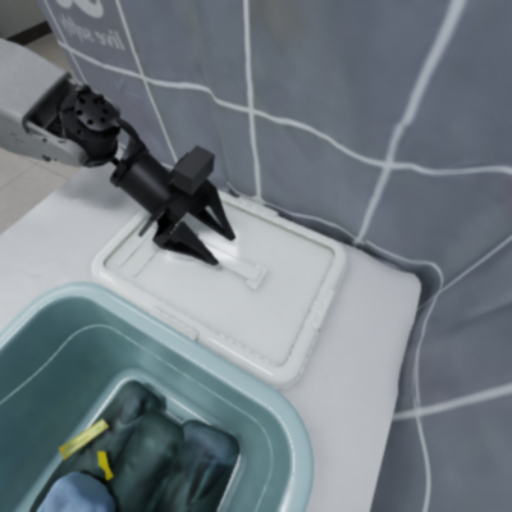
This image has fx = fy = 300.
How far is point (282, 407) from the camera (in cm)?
18.1
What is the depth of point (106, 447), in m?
0.28
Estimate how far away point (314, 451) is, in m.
0.32
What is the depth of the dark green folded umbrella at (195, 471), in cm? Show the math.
Real span ≈ 5.3 cm
Endpoints: (174, 465), (228, 482)
Span in pixels = sqrt((228 - 174)^2 + (482 - 465)^2) = 57 px
Distance = focal length * real span / span in pixels = 300 * 5.3 / 57 = 27.9 cm
